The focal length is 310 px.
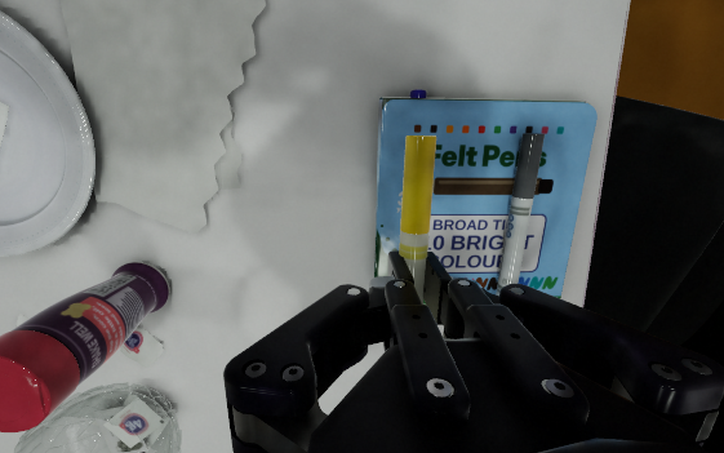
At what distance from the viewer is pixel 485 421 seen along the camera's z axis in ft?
0.226

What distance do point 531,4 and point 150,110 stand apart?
0.941 feet

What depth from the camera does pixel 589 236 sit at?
0.277 meters

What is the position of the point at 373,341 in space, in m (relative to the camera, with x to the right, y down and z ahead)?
(0.004, 0.044, 0.120)

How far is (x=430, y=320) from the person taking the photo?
0.093 metres

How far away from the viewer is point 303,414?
0.250 feet

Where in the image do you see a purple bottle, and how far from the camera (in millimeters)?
[110, 303], 207 millimeters

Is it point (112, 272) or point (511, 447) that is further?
point (112, 272)

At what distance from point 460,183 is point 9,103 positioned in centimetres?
34.0

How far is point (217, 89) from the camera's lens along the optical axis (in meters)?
0.224

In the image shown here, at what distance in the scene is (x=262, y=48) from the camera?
0.728 ft

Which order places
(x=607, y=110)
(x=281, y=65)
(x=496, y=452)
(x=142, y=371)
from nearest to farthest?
1. (x=496, y=452)
2. (x=281, y=65)
3. (x=607, y=110)
4. (x=142, y=371)

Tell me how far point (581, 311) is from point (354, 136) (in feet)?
0.610

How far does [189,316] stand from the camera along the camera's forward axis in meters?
0.280

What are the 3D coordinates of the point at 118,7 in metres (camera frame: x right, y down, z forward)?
(-0.167, -0.150, 0.207)

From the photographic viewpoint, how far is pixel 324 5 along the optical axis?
0.711 feet

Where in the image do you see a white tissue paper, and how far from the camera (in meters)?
[180,47], 0.216 meters

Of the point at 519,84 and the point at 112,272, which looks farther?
the point at 112,272

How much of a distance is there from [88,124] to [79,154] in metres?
0.024
